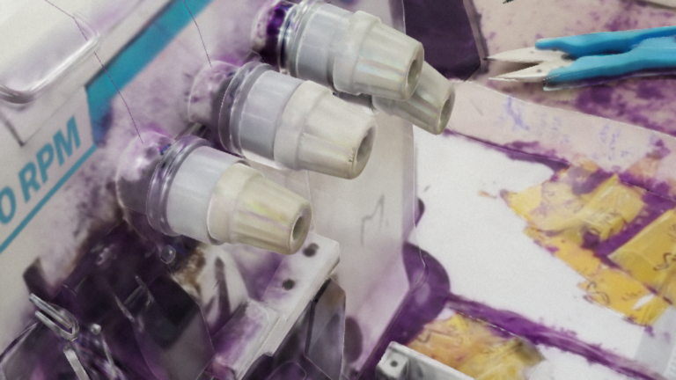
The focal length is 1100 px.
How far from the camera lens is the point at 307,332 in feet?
1.253

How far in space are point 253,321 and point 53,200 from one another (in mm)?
89

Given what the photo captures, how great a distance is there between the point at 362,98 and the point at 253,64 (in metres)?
0.059

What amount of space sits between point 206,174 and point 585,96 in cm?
33.7

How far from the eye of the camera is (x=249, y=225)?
0.263m

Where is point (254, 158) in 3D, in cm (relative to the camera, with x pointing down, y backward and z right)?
(-0.8, -29.8, -2.3)

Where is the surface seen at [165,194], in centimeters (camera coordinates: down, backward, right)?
(0.1, -26.9, -4.2)

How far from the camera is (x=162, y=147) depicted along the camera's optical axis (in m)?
0.276

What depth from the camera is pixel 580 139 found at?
21.00 inches

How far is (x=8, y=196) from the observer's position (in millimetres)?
243

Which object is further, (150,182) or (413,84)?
(413,84)

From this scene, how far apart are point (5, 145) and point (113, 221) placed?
4.7 centimetres

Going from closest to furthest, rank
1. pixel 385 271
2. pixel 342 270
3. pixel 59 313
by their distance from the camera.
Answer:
pixel 59 313, pixel 342 270, pixel 385 271

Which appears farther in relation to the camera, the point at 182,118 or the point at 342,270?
the point at 342,270

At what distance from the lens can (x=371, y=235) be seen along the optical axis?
436 mm

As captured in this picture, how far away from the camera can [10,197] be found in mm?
244

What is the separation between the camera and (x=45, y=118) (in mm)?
250
